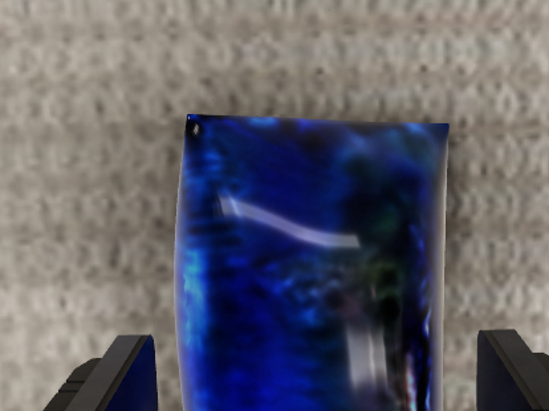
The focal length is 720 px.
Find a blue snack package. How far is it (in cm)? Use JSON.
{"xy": [284, 378], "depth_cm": 14.2}
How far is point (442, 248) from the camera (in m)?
0.151
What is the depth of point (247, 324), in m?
0.142
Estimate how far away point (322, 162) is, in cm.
14.5
